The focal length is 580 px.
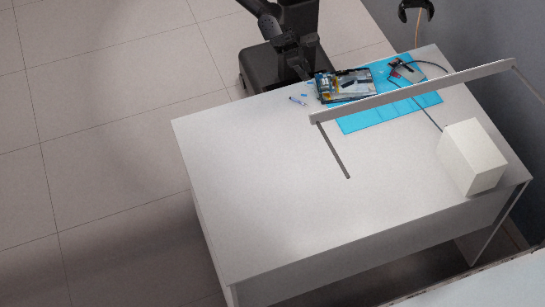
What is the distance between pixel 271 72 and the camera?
10.498 ft

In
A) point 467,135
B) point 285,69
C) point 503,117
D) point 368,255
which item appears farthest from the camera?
point 285,69

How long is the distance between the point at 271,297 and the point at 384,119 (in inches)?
32.69

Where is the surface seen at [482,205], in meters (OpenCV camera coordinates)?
(0.825, 0.205, 2.256)

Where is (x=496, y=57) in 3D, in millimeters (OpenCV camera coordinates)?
(1032, -442, 2653)

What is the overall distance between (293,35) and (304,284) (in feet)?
3.147

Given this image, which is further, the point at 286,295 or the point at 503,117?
the point at 503,117

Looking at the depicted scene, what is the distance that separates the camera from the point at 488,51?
270.0 cm

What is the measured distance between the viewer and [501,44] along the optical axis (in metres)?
2.590

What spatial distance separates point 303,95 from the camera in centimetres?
237.9

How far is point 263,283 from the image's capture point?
6.841 ft

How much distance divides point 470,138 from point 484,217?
0.479 m

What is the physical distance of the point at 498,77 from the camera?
2686 mm

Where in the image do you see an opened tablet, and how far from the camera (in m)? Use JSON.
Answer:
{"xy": [323, 83], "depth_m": 2.400}

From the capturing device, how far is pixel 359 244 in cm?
211.7

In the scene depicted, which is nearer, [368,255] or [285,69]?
[368,255]

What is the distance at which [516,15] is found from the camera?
243.7 cm

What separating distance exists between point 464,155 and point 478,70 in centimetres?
42.3
